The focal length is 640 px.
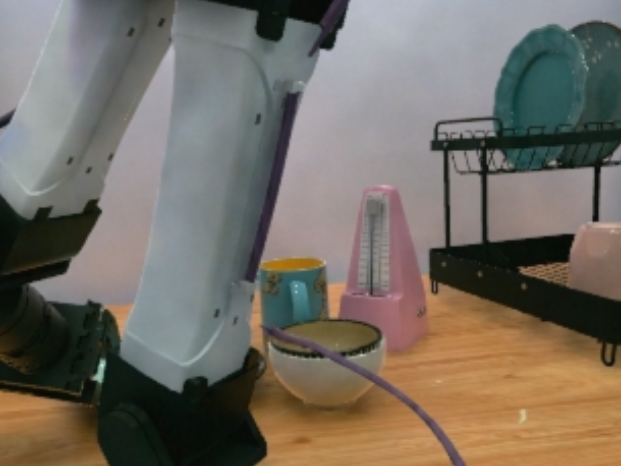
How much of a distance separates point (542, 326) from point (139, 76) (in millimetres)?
704

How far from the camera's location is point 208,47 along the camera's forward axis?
288mm

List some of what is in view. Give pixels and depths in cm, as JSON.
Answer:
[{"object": "black dish rack", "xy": [548, 302], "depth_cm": 81.9}, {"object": "white bowl", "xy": [332, 393], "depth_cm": 61.3}, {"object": "pink metronome", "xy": [385, 249], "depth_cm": 82.6}]

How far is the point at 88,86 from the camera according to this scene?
33.9 centimetres

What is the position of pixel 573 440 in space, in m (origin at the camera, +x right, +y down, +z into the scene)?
(0.221, 0.177, 0.574)

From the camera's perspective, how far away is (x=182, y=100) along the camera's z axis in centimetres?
30.7

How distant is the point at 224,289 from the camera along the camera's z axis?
326mm

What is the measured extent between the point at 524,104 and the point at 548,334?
14.88 inches

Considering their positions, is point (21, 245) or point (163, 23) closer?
point (163, 23)

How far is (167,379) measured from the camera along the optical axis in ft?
1.09

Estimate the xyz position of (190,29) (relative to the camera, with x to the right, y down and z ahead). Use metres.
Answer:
(-0.055, -0.092, 0.290)

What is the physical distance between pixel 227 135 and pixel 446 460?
369 mm

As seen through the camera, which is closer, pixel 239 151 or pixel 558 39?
pixel 239 151

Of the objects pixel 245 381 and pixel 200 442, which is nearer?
pixel 200 442

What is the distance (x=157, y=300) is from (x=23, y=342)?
0.594ft

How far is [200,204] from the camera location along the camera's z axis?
0.31 meters

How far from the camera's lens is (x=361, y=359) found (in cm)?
60.8

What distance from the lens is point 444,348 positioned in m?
0.82
